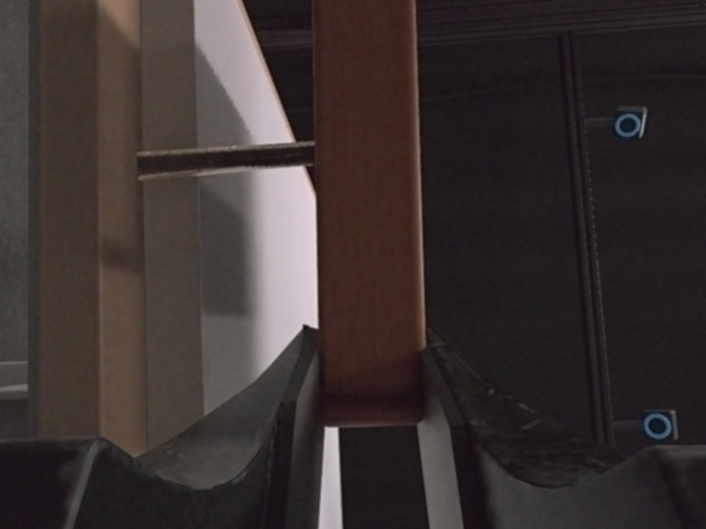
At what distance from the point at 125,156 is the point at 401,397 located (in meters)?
0.116

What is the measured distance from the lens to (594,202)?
1.837 metres

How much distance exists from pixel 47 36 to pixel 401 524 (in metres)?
1.978

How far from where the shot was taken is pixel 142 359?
187 mm

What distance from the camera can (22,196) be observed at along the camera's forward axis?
3.797 feet

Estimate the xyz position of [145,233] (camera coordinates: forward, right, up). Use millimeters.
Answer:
(194, -66, 10)

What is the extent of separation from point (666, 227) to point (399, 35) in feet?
6.329

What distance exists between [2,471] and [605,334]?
6.669ft

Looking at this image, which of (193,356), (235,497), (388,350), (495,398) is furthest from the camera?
(193,356)

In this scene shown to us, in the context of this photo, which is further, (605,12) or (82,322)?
(605,12)

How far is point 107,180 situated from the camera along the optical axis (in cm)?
16.9

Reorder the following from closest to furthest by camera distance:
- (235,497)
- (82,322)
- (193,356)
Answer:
(235,497), (82,322), (193,356)

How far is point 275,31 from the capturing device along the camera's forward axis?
5.423ft

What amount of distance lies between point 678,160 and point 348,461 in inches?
52.73

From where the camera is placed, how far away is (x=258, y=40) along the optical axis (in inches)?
65.09

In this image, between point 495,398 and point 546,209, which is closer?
point 495,398

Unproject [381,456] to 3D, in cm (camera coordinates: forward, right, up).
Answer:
(193.2, 8.9, -60.7)

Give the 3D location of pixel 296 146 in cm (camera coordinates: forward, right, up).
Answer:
(14.3, -1.3, 2.7)

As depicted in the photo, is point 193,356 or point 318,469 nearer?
point 318,469

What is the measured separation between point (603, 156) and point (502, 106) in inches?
13.01

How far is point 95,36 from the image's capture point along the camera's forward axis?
169 mm

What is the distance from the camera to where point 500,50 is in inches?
76.40

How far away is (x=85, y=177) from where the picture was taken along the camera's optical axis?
16.4 centimetres
